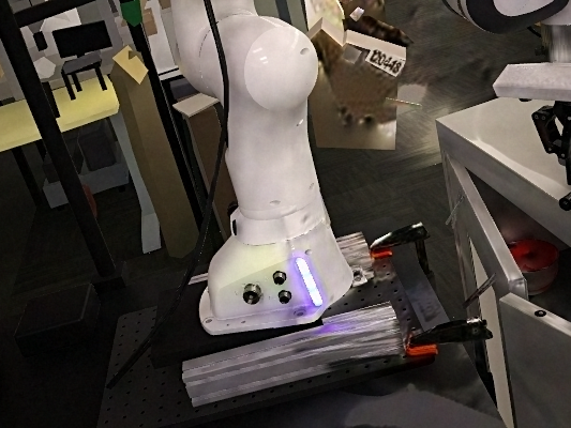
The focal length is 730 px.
### How much distance lies between the point at 470,265 and the point at 297,302, point to point? (Unit: mm) Just the number.
475

### Let me know the depth of the point at 15,324. (Unit: mm) Just the number.
1302

### i need the depth for the point at 1,325
(Unit: mm) Just the number.
1311

### Assess if the point at 297,302 is at a larger distance from the camera than the point at 470,265. Yes or no?
no

### What's the depth to the point at 304,159? (Unit: mm) Just the number.
919

